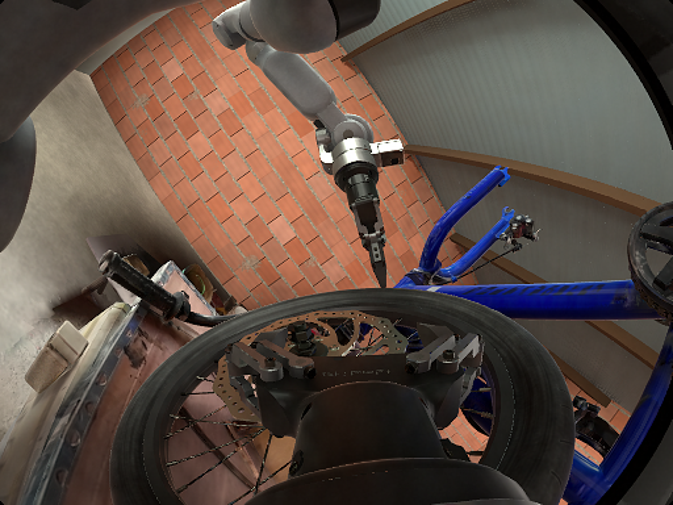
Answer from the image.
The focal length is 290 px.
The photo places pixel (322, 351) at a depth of 21.4 cm.
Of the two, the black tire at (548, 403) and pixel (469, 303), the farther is pixel (469, 303).
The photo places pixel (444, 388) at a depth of 10.1 cm.
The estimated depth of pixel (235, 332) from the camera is 34.0 cm.
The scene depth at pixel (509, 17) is 107.6 cm.
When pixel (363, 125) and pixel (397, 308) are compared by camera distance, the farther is pixel (363, 125).
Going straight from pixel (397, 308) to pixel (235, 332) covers 20.3 cm.
